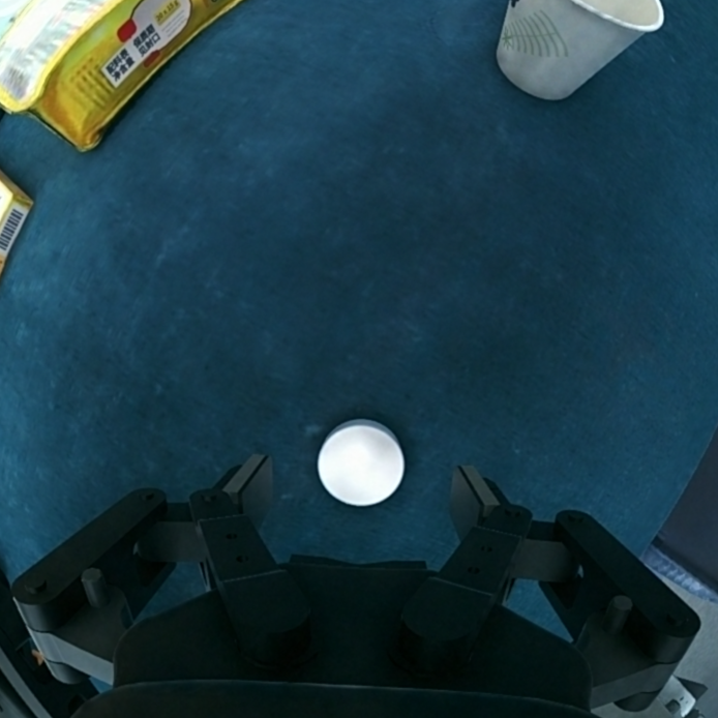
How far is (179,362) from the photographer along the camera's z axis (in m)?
0.187

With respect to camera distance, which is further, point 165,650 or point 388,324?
point 388,324

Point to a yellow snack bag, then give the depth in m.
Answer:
[131,28], 0.134 m

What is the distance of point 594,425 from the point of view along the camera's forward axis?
0.184 meters

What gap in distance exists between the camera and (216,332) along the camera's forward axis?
0.610 ft

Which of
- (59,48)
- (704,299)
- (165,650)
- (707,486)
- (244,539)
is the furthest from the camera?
(707,486)

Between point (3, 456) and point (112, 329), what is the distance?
0.483 feet

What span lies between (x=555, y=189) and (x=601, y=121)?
0.223 ft

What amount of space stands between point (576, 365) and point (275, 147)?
0.194m

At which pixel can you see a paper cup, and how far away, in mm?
[556, 55], 133 mm

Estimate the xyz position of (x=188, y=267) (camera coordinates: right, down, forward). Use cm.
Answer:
(-8.8, -4.7, 18.5)

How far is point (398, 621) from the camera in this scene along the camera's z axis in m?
0.060

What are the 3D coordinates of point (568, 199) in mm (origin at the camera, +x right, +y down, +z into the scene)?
(112, -86, 178)

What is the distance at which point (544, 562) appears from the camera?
92 mm

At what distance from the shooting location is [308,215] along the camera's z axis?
0.182m

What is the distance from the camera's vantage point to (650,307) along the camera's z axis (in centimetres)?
18.0

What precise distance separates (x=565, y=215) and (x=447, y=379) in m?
0.109

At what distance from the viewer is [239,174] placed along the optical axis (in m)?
0.182

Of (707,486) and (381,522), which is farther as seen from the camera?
(707,486)
